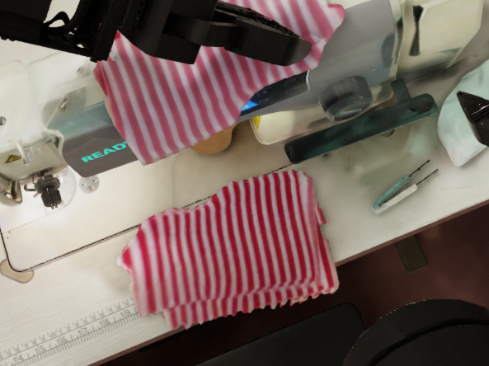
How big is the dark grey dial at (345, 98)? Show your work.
Actual size ~ 5.6 cm
Endpoints: (322, 110), (369, 87)
Apparent size = sqrt((369 - 322)**2 + (110 - 87)**2) = 52 px
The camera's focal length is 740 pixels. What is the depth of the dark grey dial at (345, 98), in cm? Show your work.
Distance from the camera = focal length * actual size / apparent size = 740 * 5.6 / 52 = 79.7 cm
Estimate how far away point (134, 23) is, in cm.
52.9
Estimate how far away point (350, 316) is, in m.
1.275
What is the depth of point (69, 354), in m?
0.829
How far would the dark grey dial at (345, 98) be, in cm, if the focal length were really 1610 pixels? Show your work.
Distance from the camera = focal length * actual size / apparent size = 1610 * 5.6 / 52 = 173.4 cm
